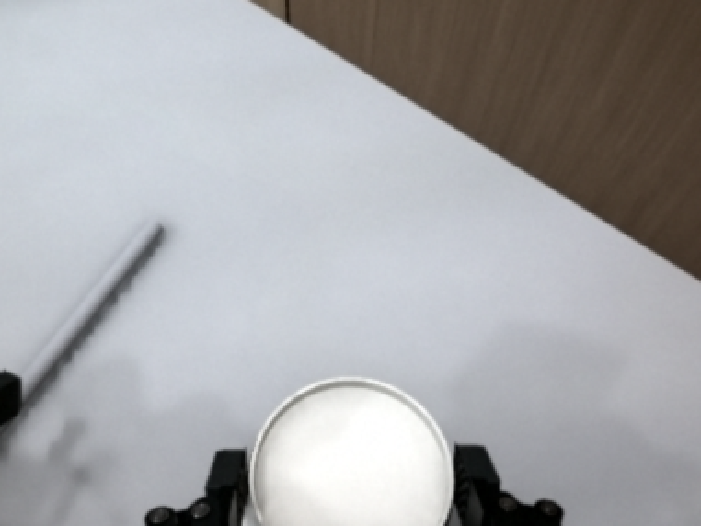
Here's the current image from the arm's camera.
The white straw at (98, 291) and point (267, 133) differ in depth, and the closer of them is the white straw at (98, 291).
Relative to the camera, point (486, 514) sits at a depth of 13.8 cm.
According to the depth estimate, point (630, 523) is 24.4 cm from the camera.
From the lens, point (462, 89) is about 37.4 cm away.
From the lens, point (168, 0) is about 46.6 cm away.
